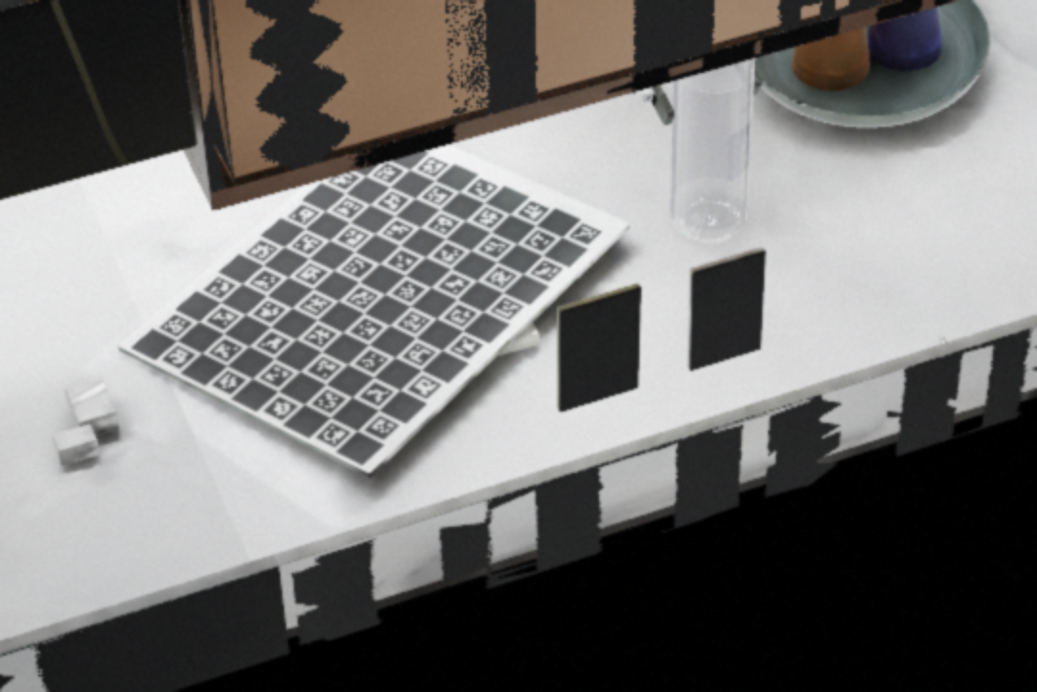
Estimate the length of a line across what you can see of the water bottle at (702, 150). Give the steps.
Physical size ≈ 7.1 cm
Edge pixels: (672, 149), (750, 152)
Size in pixels = √((750 − 672)² + (152 − 149)²) = 78 px
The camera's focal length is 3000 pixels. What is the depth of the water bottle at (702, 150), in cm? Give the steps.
Distance = focal length × physical size / size in pixels = 3000 × 7.1 / 78 = 273.1 cm
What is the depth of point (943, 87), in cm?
294.1
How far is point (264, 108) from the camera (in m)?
2.066
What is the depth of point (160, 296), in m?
2.757
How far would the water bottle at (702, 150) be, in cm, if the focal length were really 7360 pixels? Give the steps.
Distance = focal length × physical size / size in pixels = 7360 × 7.1 / 78 = 669.9 cm
